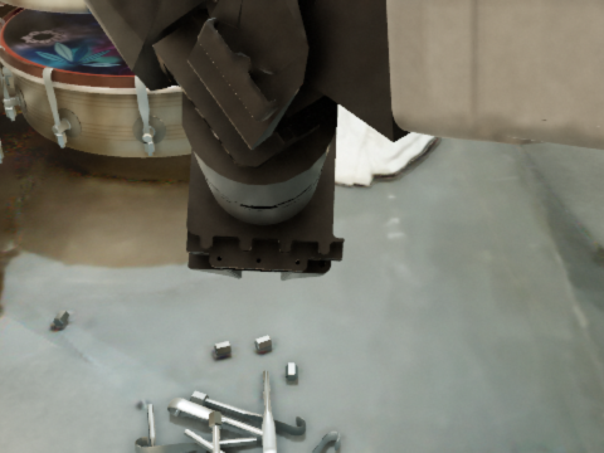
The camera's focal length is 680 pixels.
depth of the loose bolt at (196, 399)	56.9 centimeters
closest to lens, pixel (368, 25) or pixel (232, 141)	pixel (368, 25)
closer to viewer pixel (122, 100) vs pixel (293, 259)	pixel (293, 259)
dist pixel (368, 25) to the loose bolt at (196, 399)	45.8 centimeters
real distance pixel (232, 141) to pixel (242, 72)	4.9 centimeters
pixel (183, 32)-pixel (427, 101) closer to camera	pixel (427, 101)
